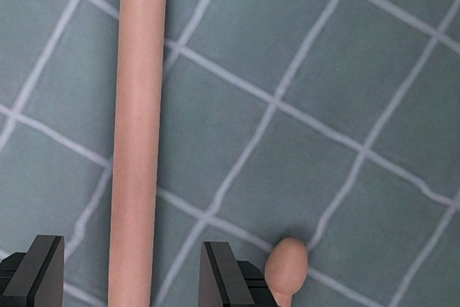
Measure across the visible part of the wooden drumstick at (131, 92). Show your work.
Real size: about 1.5 cm
Edge pixels: (116, 92), (160, 94)
Size in pixels = sqrt((160 - 116)^2 + (94 - 92)^2) = 44 px
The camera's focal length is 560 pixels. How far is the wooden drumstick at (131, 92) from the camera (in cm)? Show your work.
Distance = focal length * real size / size in pixels = 560 * 1.5 / 44 = 19.1 cm
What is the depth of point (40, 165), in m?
0.199
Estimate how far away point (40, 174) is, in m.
0.199
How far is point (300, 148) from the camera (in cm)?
20.0
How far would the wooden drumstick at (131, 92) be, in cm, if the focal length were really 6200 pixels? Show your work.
Distance = focal length * real size / size in pixels = 6200 * 1.5 / 44 = 211.4 cm
